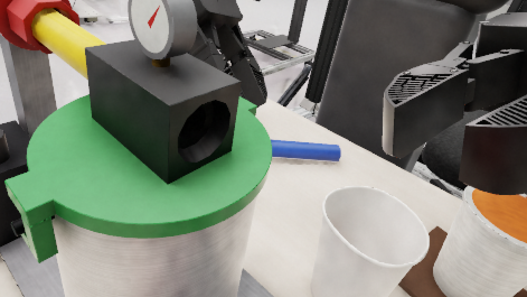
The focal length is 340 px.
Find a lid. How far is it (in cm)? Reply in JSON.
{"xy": [189, 154], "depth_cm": 15.3}
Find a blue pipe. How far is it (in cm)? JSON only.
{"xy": [286, 147], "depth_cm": 43.9}
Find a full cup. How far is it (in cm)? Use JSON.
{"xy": [481, 231], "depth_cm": 25.9}
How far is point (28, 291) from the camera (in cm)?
25.5
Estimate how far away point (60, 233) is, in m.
0.146
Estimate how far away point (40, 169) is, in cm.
13.9
